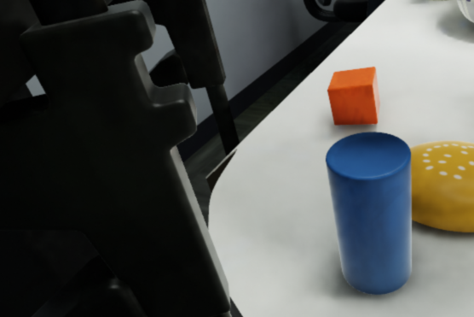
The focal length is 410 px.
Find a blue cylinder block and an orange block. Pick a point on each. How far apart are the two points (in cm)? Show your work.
Blue cylinder block: at (381, 246), depth ≈ 14.7 cm
Orange block: at (347, 102), depth ≈ 26.4 cm
Difference in the image plane ≈ 7.0 cm
Depth difference = 26.4 - 14.7 = 11.7 cm
Total distance = sqrt(difference in the image plane^2 + depth difference^2) = sqrt(7.0^2 + 11.7^2) = 13.6 cm
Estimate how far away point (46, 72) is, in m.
0.085
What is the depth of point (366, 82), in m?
0.257
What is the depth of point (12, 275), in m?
0.211
